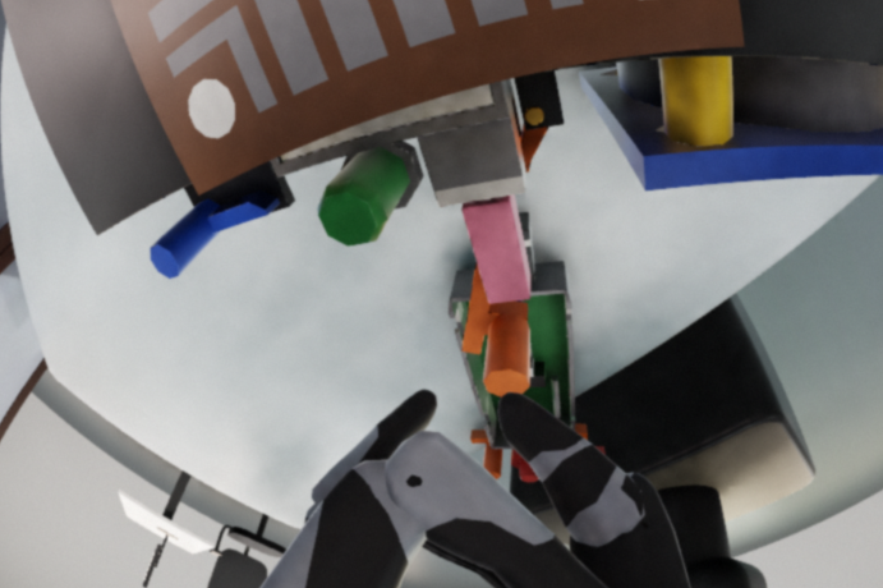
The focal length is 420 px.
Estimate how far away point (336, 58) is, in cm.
6.1
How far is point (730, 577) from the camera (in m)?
0.301
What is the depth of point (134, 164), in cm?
8.2
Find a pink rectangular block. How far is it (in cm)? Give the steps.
Position in the image: (505, 283)
Edges: (474, 255), (525, 245)
Size in pixels = sqrt((525 - 474)**2 + (255 - 245)**2) = 52 px
Real size ~ 1.6 cm
Distance = focal length * real size / size in pixels = 420 * 1.6 / 52 = 12.9 cm
